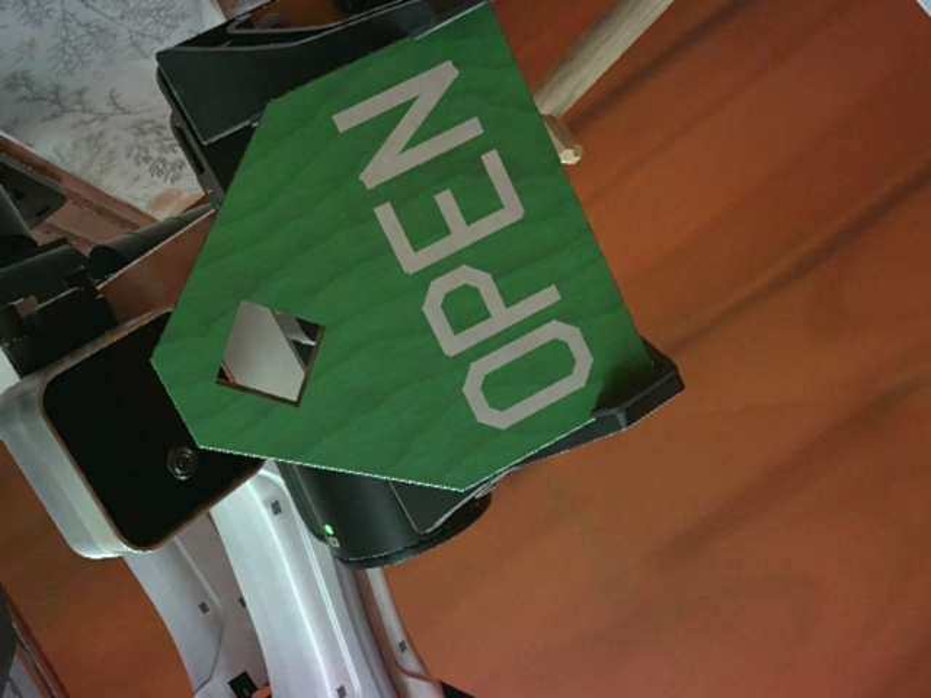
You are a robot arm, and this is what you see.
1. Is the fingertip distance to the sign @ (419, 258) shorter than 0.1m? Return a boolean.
True
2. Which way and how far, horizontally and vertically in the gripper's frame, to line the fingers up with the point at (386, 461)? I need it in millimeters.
17mm to the left, 38mm down
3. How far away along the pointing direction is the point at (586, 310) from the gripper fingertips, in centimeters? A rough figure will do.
About 9cm
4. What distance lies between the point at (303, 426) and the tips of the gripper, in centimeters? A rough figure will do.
About 8cm
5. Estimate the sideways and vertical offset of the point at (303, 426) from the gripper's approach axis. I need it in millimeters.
30mm to the left, 31mm down
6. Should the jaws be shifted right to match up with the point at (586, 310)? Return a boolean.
True
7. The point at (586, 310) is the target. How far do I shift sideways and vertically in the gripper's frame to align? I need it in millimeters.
17mm to the right, 19mm down
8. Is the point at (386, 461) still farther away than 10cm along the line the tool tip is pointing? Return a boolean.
False
